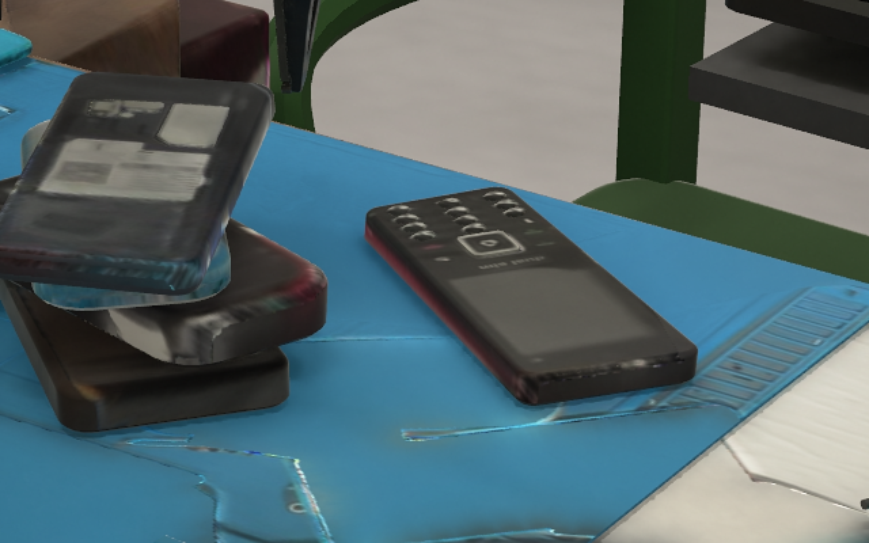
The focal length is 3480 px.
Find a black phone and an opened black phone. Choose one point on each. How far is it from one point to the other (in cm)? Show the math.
Black phone: pixel (102, 398), depth ≈ 94.7 cm
Opened black phone: pixel (175, 143), depth ≈ 100.5 cm
Gap in the image plane ≈ 7.3 cm
Depth gap = 100.5 - 94.7 = 5.8 cm
Total distance = √(gap in the image plane² + depth gap²) = √(7.3² + 5.8²) = 9.3 cm
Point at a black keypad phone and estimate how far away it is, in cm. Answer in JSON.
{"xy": [493, 278], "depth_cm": 102.7}
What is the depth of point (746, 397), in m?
0.984
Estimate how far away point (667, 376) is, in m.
0.984
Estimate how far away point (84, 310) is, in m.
0.951
